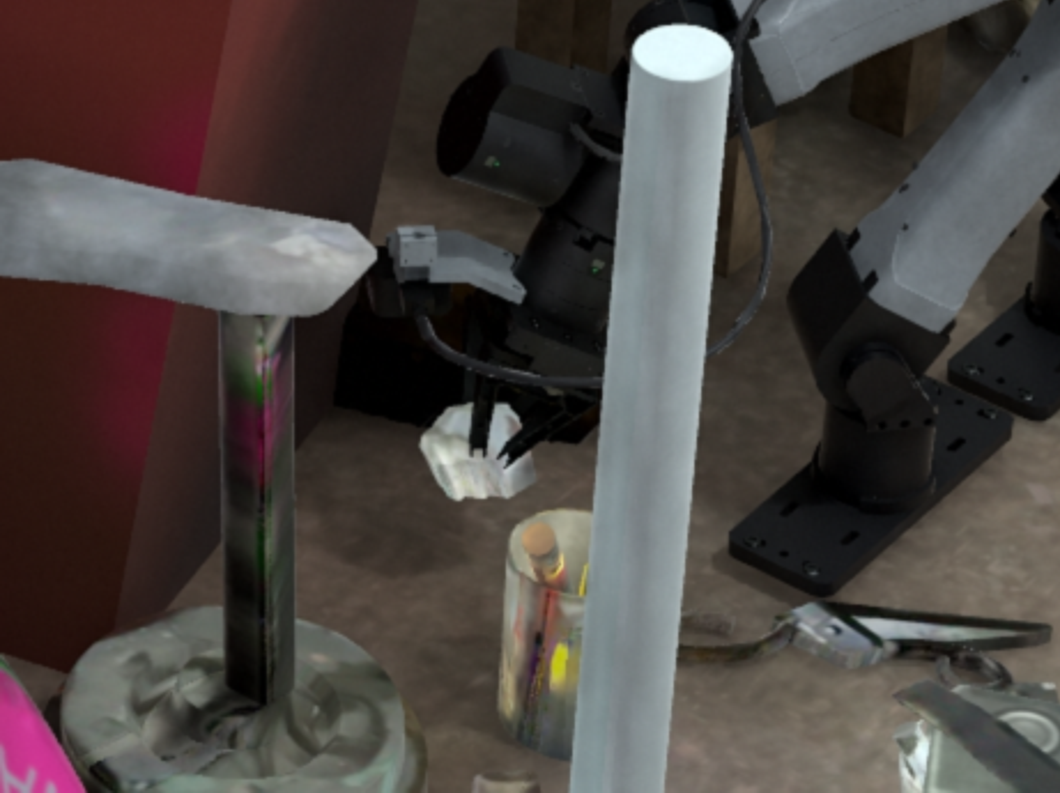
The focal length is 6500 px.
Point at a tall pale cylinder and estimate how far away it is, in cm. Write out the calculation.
Position in the image: (677, 185)
Edge pixels: (602, 406), (698, 414)
Apparent size = √((698 − 602)² + (414 − 406)²) = 96 px
Real size ≈ 4.0 cm
Depth = focal length × real size ÷ apparent size = 6500 × 4.0 ÷ 96 = 270.8 cm
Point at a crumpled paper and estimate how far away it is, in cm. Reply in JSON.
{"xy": [451, 440], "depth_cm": 350.0}
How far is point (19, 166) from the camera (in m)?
3.226
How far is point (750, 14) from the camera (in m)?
3.392
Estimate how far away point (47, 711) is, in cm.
340.8
